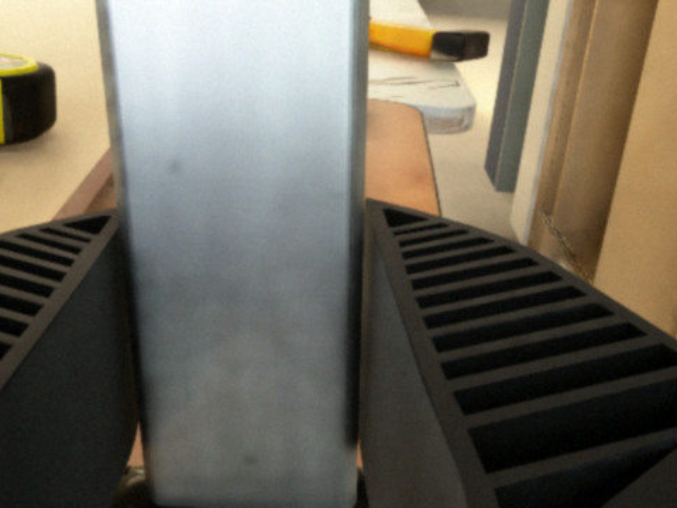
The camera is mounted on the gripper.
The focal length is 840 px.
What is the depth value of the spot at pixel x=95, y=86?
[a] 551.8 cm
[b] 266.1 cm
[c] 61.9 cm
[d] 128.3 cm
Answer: c
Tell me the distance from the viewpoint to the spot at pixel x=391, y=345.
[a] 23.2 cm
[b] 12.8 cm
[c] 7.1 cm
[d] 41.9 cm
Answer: c
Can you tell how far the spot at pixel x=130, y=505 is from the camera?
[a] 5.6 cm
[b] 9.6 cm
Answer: b
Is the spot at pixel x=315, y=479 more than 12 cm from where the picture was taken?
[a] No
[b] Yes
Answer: a
